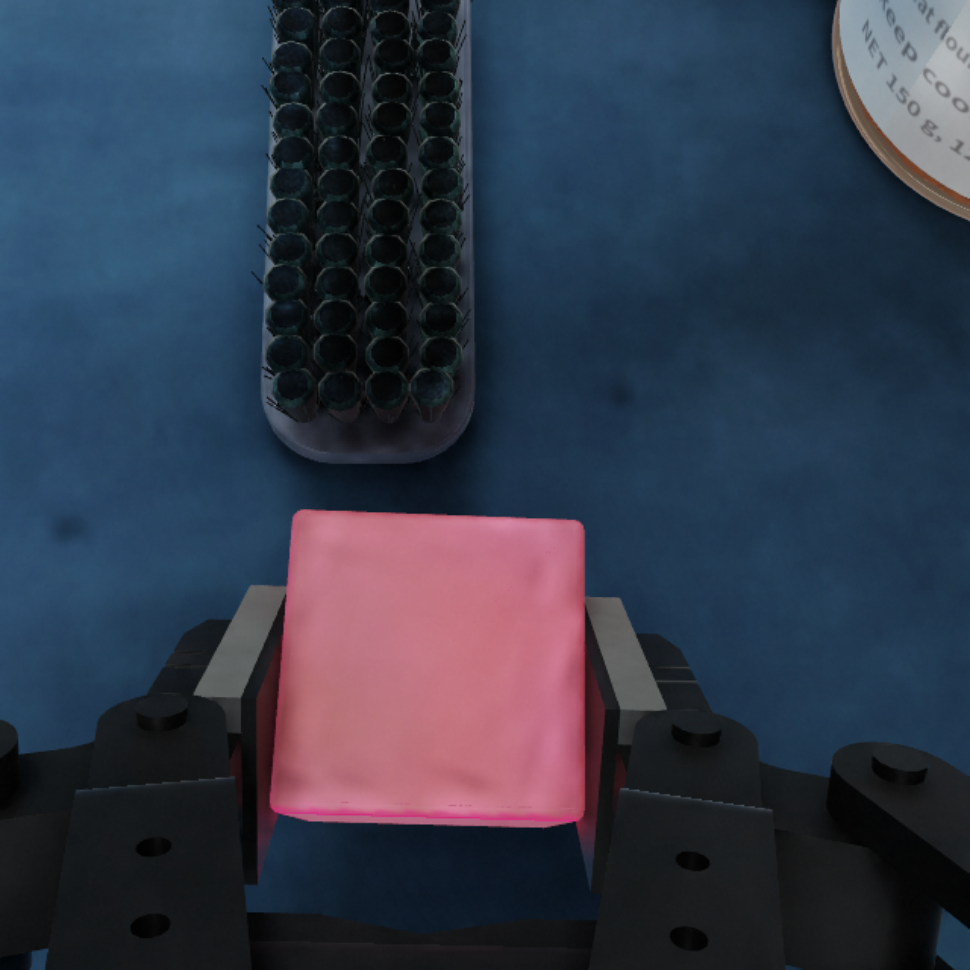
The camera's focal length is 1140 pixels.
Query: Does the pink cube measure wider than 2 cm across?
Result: Yes
